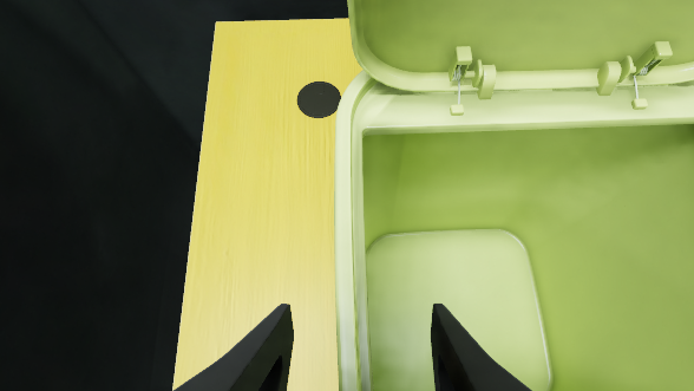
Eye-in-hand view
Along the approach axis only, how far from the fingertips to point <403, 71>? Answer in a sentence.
The gripper's remaining advance to be level with point <403, 71> is 4.2 inches.
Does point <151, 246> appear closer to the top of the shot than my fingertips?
Yes.
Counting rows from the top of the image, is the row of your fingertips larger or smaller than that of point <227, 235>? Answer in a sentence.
The row number is larger for the fingertips.
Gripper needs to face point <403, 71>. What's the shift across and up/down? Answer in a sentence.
Aiming the tool tip at point <403, 71> without moving forward requires 0.7 inches right and 2.2 inches up.
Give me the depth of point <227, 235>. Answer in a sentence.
The estimated depth of point <227, 235> from the camera is 17.9 inches.
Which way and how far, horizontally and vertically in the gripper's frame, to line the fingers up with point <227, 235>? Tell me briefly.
You'd move 6.7 inches left and 6.2 inches down.
